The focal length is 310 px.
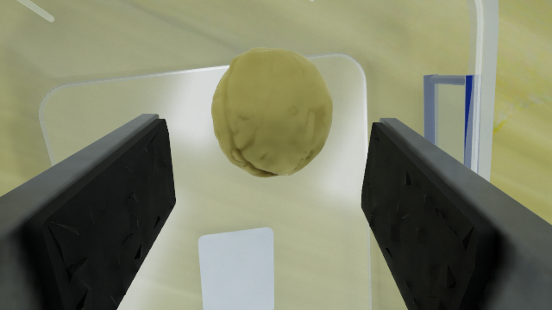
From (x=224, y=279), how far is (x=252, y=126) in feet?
0.26

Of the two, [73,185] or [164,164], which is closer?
[73,185]

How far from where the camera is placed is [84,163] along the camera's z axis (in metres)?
0.05

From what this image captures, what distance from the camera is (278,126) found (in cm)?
8.2

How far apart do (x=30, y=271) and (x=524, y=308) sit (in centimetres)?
5.4

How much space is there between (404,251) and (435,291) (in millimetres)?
11

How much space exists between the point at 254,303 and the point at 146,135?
102 mm

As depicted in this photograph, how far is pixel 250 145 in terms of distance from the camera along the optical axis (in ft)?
0.28

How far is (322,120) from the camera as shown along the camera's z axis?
8.9 centimetres

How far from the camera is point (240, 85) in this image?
84mm

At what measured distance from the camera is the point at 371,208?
0.07 metres

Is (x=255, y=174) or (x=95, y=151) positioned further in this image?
(x=255, y=174)

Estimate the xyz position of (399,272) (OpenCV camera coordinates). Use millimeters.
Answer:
(23, 21, 57)

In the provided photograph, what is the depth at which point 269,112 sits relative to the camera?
0.08 metres

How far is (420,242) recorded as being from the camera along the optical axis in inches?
1.93

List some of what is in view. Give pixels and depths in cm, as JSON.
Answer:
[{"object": "walnut", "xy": [268, 109], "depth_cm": 8.1}]

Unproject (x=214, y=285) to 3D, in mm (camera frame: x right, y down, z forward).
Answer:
(-26, 55, 133)
